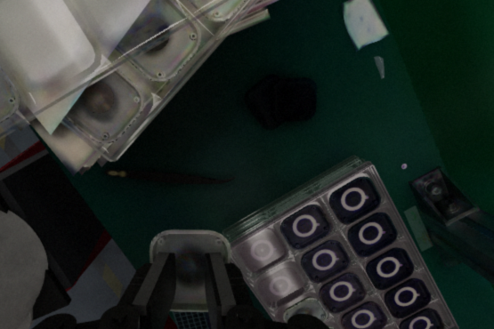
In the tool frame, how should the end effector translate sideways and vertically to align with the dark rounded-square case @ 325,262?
You'd move 124 mm to the right and 99 mm down.
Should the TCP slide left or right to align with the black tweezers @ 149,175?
My answer: left.
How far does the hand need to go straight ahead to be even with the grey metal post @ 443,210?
Something like 194 mm.
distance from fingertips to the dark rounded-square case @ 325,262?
My estimate: 232 mm.
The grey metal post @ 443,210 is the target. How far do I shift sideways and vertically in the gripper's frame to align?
To center the grey metal post @ 443,210 on the tool axis, the gripper moves 249 mm to the right and 54 mm down.
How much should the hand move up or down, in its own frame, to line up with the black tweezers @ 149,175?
The up/down offset of the black tweezers @ 149,175 from the tool axis, in the gripper's own frame, is 19 mm down.
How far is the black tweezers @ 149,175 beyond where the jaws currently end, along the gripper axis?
202 mm forward.
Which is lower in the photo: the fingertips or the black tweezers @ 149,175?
In the photo, the fingertips appear lower than the black tweezers @ 149,175.
